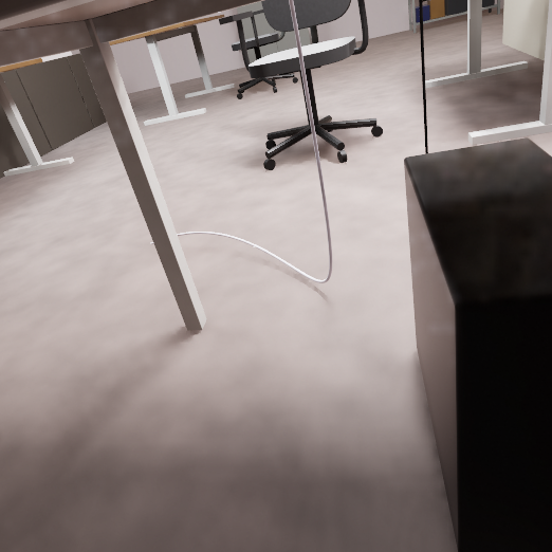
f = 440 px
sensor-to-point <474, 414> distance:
0.467m
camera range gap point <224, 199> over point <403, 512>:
1.306m
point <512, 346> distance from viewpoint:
0.415m
